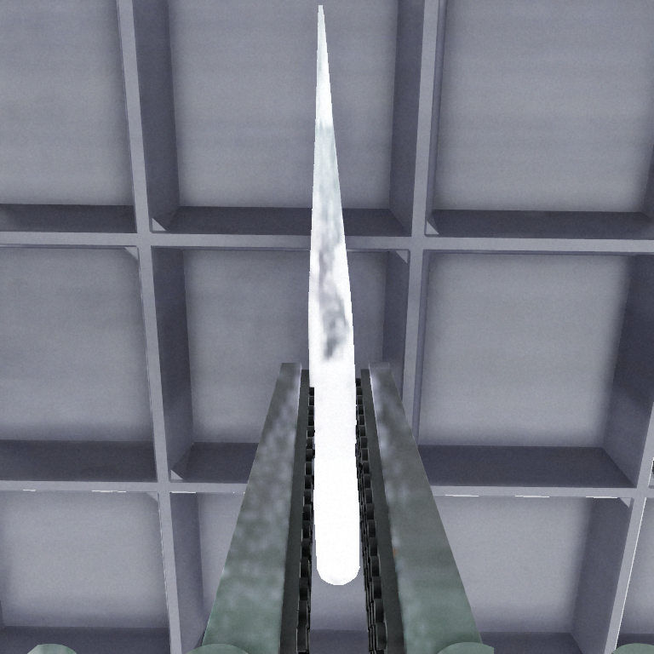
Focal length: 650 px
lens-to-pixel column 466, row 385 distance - 17.8cm
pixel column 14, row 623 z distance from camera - 20.5cm
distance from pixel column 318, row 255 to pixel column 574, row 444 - 10.1cm
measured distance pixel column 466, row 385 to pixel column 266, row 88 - 9.2cm
